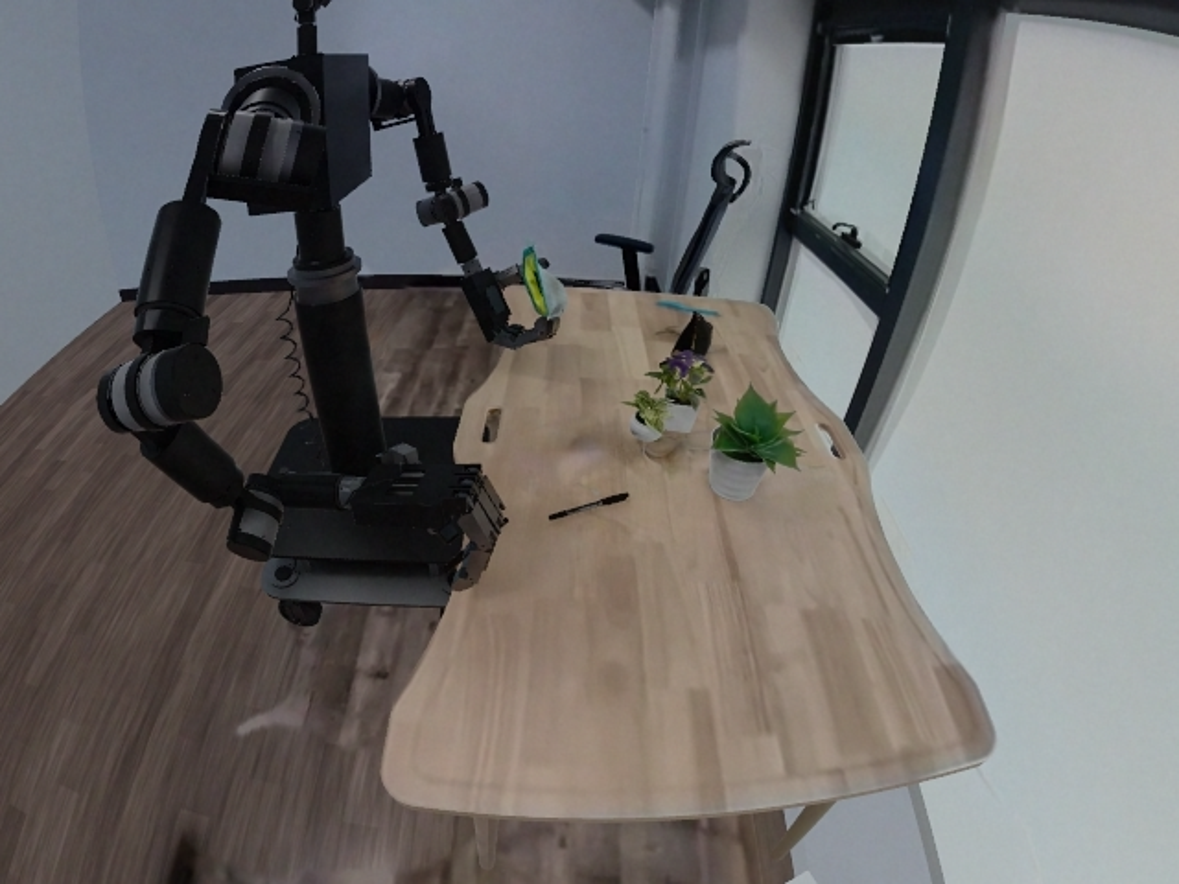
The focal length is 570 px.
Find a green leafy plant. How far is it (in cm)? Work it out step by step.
Position in the image: (737, 442)
Edge pixels: (709, 461), (792, 417)
Span in pixels = sqrt((792 - 709)^2 + (461 - 417)^2) = 94 px
Physical span ≈ 15.6 cm
Depth = focal length * physical span / span in pixels = 570 * 15.6 / 94 = 94.6 cm
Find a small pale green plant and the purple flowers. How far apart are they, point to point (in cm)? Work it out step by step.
Small pale green plant: pixel (649, 428), depth ≈ 102.4 cm
Purple flowers: pixel (682, 417), depth ≈ 105.8 cm
Gap across the image ≈ 7.0 cm
Depth gap = 105.8 - 102.4 = 3.4 cm
Distance = sqrt(gap across the image^2 + depth gap^2) = sqrt(7.0^2 + 3.4^2) = 7.8 cm
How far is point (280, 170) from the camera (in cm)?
54.7
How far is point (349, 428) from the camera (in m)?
1.238
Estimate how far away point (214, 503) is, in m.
0.595
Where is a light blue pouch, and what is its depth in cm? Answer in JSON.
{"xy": [548, 302], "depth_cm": 113.4}
